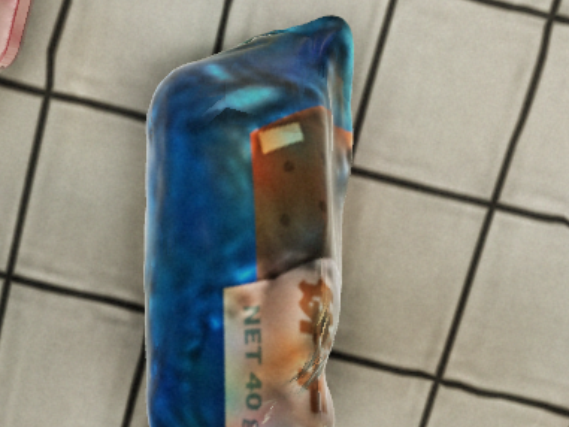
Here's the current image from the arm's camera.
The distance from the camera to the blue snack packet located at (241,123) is 18.6 cm.
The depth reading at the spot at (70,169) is 22.4 cm.
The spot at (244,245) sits 18.7 cm from the camera.
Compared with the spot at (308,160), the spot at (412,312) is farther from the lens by 4.8 cm.
